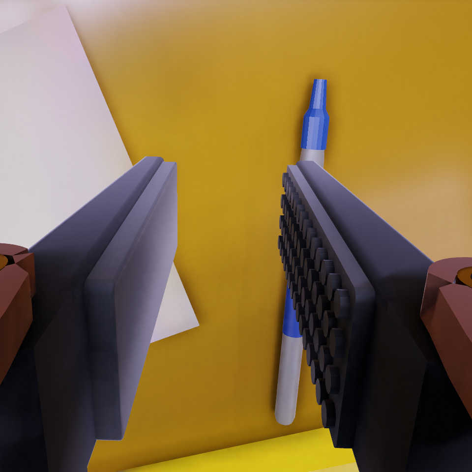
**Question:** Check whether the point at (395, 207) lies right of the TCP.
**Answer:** Yes.

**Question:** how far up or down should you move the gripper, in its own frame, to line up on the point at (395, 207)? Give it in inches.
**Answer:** It's 0.9in down.

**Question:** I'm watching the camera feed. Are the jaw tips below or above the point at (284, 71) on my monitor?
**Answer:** In the picture, the jaw tips are below the point at (284, 71).

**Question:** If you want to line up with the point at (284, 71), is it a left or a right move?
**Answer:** Right.

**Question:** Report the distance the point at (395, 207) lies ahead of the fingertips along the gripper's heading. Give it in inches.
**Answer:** The point at (395, 207): 3.0in.

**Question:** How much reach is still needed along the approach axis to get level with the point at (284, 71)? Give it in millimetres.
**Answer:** Approximately 78mm.

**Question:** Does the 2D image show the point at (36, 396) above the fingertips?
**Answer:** No.

